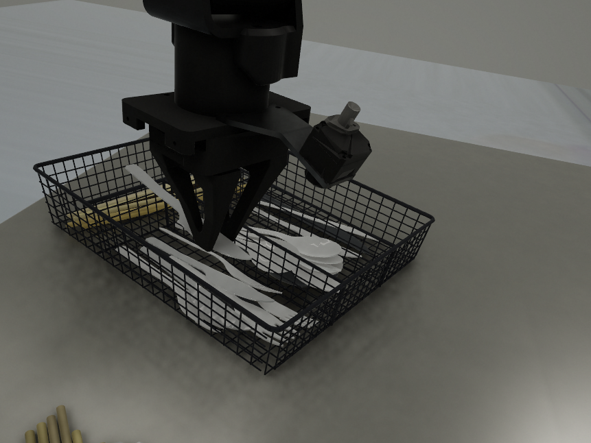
Prompt: please estimate depth for the white knife near (163, 193)
Response: Around 0.408 metres.

Prompt: please estimate depth for the point at (197, 108)
Response: Around 0.289 metres.

Prompt: please estimate depth for the point at (336, 132)
Response: Around 0.255 metres.

Prompt: please estimate depth for the point at (219, 149)
Response: Around 0.282 metres.

Prompt: please estimate depth for the point at (367, 151)
Response: Around 0.256 metres.

Prompt: please estimate depth for the point at (294, 44)
Response: Around 0.299 metres.

Prompt: Which of these two is further from the camera: the point at (347, 310), the point at (220, 190)?
Response: The point at (347, 310).

Prompt: I need the actual distance from the white knife near (163, 193) to the point at (197, 108), not the on-screen one.
Response: Around 0.135 metres.

